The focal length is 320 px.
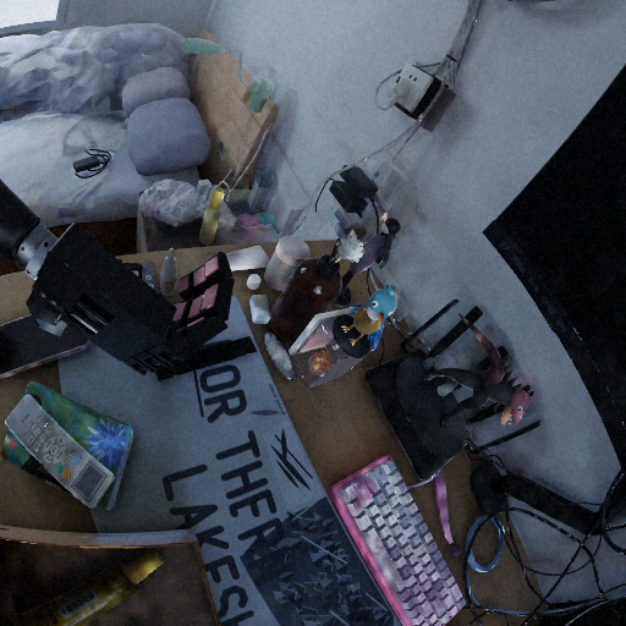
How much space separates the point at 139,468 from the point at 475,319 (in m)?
0.562

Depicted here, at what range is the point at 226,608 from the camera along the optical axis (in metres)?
0.244

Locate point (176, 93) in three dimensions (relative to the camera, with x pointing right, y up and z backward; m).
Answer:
(-0.643, 1.035, -1.139)

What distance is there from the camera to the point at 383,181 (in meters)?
0.602

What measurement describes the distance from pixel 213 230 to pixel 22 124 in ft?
4.225

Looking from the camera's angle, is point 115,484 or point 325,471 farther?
point 325,471

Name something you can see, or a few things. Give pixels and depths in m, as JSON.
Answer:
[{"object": "brown bottle", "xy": [313, 296], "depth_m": 0.418}, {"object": "tall yellow bottle", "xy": [117, 586], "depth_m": 0.186}, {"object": "clear display box", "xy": [333, 364], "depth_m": 0.410}, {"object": "black router", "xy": [429, 466], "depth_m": 0.444}, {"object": "pink keyboard", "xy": [415, 603], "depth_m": 0.300}]

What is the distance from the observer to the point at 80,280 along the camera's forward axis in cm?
20.7

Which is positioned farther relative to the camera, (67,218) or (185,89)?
(185,89)

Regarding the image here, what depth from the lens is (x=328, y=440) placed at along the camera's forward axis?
0.435 metres

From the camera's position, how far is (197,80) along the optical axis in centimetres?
138.7

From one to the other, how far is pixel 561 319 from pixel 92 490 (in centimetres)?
44.6

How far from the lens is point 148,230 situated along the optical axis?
0.802 meters

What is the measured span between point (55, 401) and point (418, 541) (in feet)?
1.667

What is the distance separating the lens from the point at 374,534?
350 mm

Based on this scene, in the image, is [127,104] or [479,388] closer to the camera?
[479,388]

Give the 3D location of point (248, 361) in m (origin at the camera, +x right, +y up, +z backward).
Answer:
(-0.094, -0.071, -0.453)

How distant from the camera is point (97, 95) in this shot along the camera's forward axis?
41.85 inches
